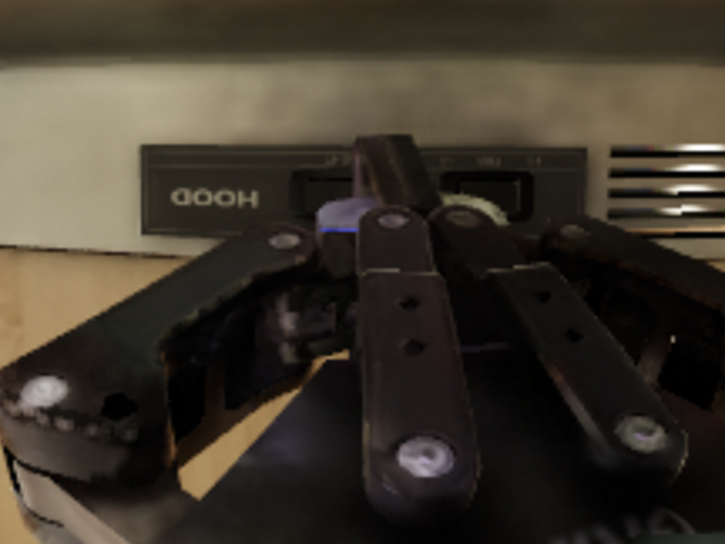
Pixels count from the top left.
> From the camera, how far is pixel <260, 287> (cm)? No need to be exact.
11cm
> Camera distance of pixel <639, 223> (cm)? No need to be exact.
24cm
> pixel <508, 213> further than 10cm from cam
Yes
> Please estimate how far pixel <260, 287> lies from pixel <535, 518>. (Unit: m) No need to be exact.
0.05m
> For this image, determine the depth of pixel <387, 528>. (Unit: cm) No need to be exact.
8cm
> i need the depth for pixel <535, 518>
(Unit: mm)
77mm
